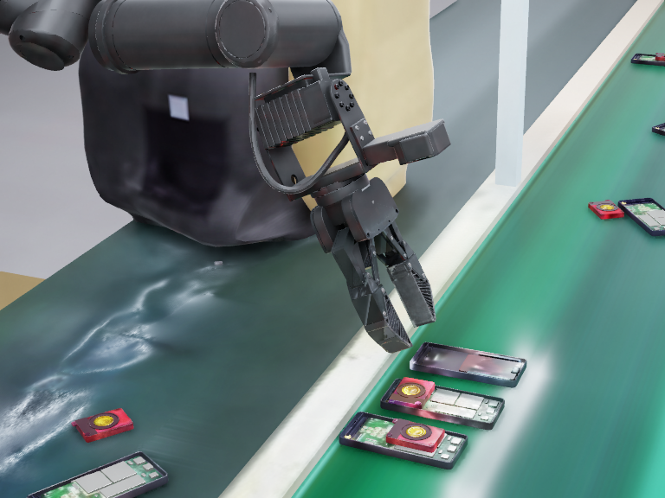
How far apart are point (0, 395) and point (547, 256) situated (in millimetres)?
682

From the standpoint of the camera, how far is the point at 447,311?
1349 mm

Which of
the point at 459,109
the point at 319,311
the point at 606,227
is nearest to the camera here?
the point at 319,311

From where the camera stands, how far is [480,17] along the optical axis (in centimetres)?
264.5

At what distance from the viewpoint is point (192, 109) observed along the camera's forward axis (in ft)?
4.677

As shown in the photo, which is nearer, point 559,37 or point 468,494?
point 468,494

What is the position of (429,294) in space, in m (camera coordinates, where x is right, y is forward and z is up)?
(0.100, 1.229, -0.047)

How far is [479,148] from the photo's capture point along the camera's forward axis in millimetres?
1834

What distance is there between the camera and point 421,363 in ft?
4.032

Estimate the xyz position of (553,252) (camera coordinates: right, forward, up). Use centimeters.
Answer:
(27.7, 149.5, -0.4)

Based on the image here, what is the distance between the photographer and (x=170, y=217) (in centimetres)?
144.3

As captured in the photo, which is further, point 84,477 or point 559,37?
point 559,37

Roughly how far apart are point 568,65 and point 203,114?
105.4cm

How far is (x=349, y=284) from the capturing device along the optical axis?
115.4 centimetres

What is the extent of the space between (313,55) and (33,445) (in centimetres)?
46.0

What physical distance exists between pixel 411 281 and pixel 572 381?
190mm

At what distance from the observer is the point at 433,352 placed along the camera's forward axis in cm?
125.3

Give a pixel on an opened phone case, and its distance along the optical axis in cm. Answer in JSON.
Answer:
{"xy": [457, 402], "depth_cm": 115.3}
